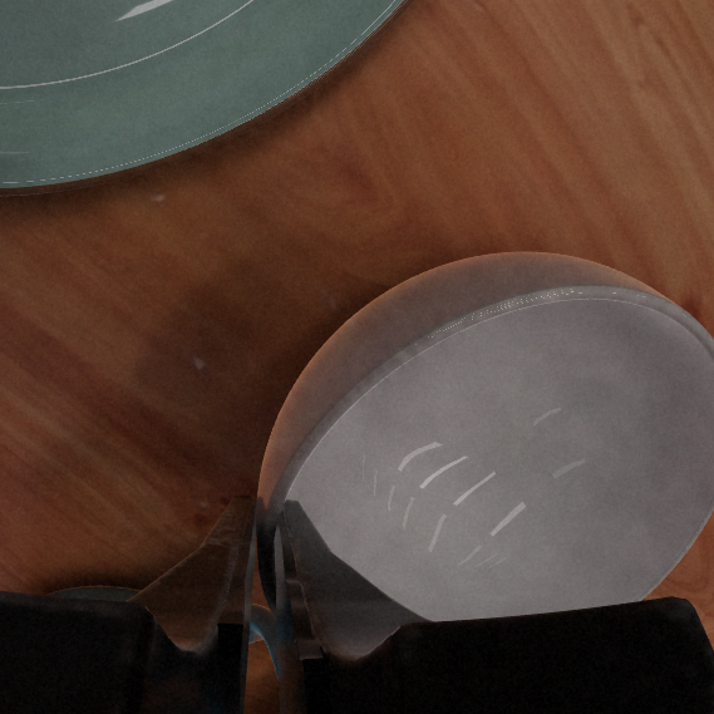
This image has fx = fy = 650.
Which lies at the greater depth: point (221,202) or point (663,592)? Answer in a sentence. It's point (663,592).
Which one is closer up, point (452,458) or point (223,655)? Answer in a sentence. It looks like point (223,655) is nearer.
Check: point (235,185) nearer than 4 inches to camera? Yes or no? No.
